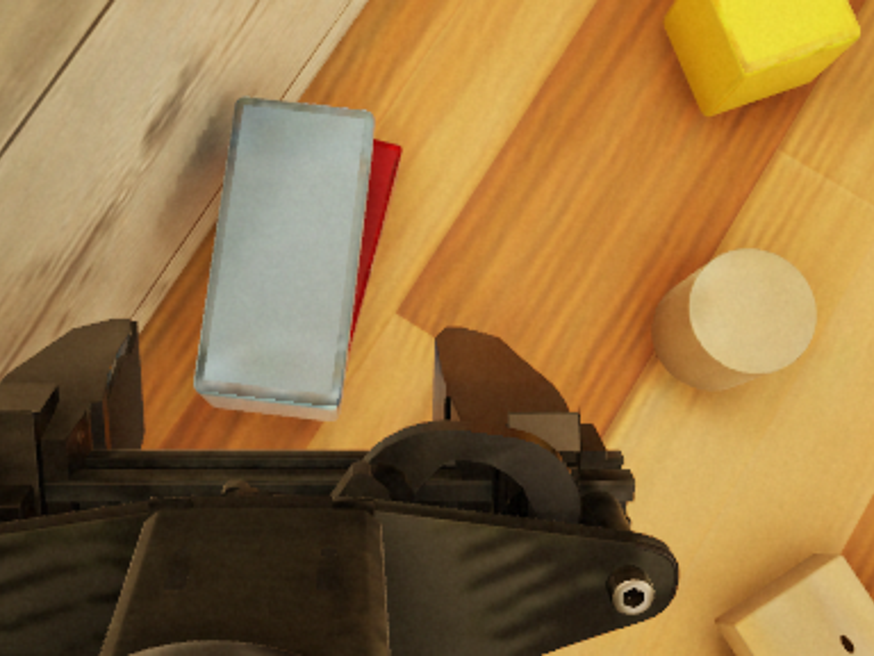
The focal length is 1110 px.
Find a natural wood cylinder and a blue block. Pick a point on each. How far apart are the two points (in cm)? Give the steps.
Natural wood cylinder: at (724, 304), depth ≈ 24.0 cm
Blue block: at (297, 292), depth ≈ 21.1 cm
Offset across the image ≈ 9.2 cm
Depth offset = 24.0 − 21.1 = 2.9 cm
Distance = √(offset across the image² + depth offset²) = √(9.2² + 2.9²) = 9.6 cm
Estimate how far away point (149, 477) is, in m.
0.152
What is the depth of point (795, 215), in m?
0.274
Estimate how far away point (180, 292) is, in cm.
27.0
